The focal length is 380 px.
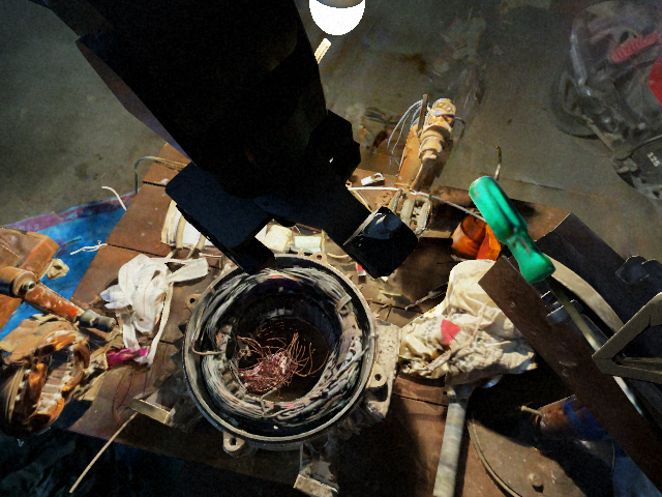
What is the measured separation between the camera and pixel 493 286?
45.8cm

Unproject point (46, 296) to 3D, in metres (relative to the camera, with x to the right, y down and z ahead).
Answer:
(-0.294, 0.050, 0.390)

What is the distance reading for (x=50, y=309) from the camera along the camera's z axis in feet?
1.307

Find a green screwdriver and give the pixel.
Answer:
(516, 228)

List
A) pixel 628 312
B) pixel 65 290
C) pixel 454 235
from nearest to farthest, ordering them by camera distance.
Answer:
pixel 628 312 → pixel 454 235 → pixel 65 290

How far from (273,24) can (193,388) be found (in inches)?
16.69

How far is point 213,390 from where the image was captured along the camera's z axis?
1.471 feet

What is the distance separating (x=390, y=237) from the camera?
6.78 inches

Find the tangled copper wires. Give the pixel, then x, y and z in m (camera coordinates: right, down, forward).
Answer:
[278, 366], at (-0.072, 0.162, 0.522)

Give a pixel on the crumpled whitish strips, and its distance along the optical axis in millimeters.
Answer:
[136, 293], 631 millimeters

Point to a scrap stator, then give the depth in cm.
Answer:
[32,382], 42.4 cm

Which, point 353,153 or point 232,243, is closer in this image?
point 232,243

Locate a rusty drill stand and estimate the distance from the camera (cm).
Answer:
(429, 133), 56.7 cm

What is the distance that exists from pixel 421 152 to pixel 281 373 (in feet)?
1.240

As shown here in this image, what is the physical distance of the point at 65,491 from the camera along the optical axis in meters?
1.130

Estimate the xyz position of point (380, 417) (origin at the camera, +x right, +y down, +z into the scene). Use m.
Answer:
(0.061, 0.210, 0.470)

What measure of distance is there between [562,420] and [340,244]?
0.500 metres

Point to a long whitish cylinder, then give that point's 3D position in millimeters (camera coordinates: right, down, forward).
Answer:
(449, 439), at (180, 290, 573)

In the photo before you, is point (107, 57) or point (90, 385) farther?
point (90, 385)

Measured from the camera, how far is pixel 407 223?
0.606 m

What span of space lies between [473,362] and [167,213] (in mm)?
625

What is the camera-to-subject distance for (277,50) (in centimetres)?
15.0

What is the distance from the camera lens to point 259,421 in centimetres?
45.5
